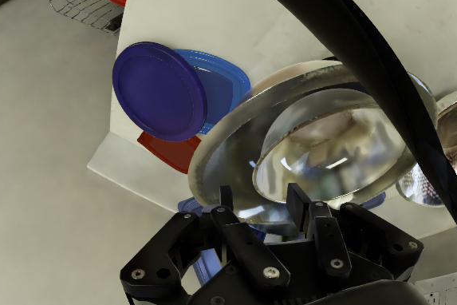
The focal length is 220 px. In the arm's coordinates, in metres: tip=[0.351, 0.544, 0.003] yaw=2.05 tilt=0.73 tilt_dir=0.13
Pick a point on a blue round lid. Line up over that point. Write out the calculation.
Blue round lid: pixel (140, 81)
Going straight down, the gripper lands at: (267, 150)
Gap right in the picture ≈ -0.212 m
Gap up in the picture ≈ -0.039 m, ignoring height (the point only appears above the landing spot because of the viewpoint)
Picture right, in the arm's axes = (cos(yaw), sin(yaw)) = (cos(2.05), sin(2.05)) = (-0.461, 0.887)
Picture up, in the arm's axes = (-sin(yaw), cos(yaw)) = (-0.887, -0.461)
Move = gap right * picture right + gap up * picture up = -0.212 * (-0.461, 0.887) + (-0.039) * (-0.887, -0.461) = (0.132, -0.170) m
Goal = tip + move = (0.351, 0.544) + (0.132, -0.170) = (0.483, 0.374) m
Distance to move = sqrt(0.132^2 + (-0.170)^2) = 0.215 m
Already lined up (within 0.02 m)? 0.215 >= 0.02, so no
